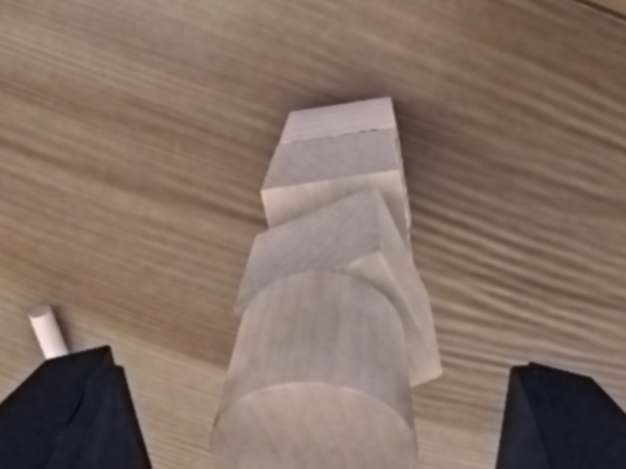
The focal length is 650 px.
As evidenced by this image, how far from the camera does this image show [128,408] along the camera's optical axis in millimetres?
90

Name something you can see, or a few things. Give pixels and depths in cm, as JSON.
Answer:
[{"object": "wooden cylinder", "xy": [320, 405], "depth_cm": 8.4}, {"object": "wooden cube", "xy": [288, 195], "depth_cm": 13.5}]

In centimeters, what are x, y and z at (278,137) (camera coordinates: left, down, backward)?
(1.1, -2.9, -19.2)

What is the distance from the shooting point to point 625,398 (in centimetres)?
23.3

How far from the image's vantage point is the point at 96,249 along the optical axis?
0.214 meters

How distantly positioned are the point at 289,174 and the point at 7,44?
0.112m

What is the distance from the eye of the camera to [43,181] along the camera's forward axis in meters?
0.204

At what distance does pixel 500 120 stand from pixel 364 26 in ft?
0.163

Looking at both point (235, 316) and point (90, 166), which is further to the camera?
point (235, 316)

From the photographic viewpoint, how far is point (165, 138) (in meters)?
0.195

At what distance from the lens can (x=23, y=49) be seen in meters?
0.185

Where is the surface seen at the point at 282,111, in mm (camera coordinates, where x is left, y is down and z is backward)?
(9, -36, -189)

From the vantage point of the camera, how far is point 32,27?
0.595 feet

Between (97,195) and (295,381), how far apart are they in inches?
5.65

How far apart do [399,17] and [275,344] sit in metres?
0.117

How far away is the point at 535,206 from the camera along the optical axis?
19.8 cm
